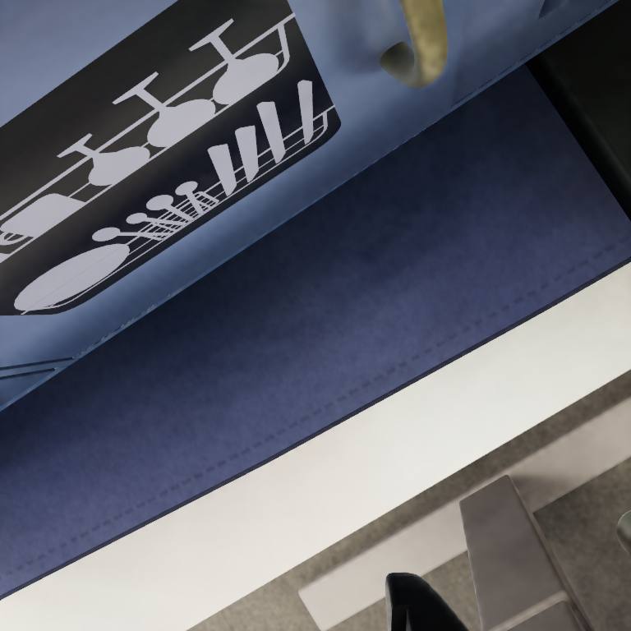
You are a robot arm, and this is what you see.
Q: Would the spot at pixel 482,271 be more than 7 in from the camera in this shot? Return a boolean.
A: True
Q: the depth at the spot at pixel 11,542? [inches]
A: 19.4 in
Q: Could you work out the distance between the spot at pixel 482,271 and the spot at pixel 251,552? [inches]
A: 9.2 in
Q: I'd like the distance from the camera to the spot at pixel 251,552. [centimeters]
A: 47.0 cm
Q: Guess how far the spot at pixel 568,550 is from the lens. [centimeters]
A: 114.1 cm
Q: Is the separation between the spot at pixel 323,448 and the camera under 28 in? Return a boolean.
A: True
